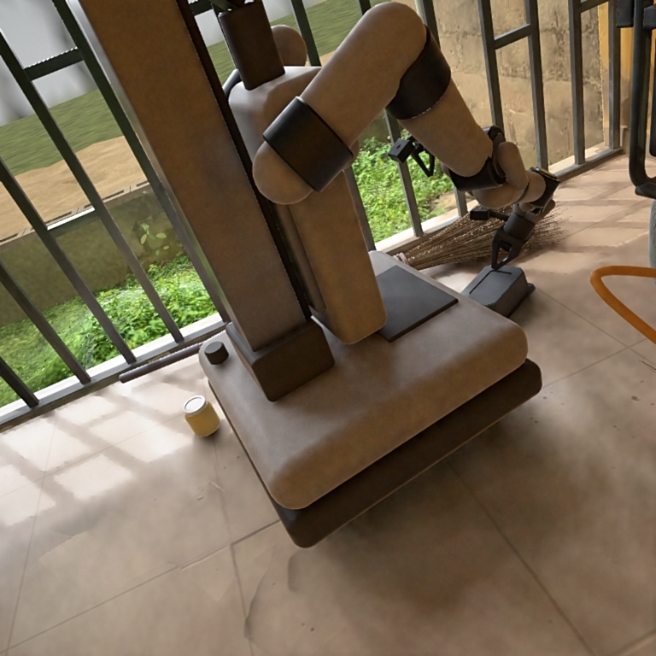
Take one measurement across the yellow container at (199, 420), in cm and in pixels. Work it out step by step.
True size ≈ 6.3 cm
Edge pixels: (190, 427), (215, 411)
Apparent size = √((215 − 190)² + (427 − 411)²) = 30 px
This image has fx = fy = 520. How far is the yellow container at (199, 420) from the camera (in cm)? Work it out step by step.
Distance = focal length × true size ÷ apparent size = 520 × 6.3 ÷ 30 = 109.2 cm
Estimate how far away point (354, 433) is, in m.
0.748
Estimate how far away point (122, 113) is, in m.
1.139
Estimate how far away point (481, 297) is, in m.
1.144
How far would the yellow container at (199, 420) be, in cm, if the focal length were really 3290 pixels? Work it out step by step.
Distance = focal length × true size ÷ apparent size = 3290 × 6.3 ÷ 30 = 690.9 cm
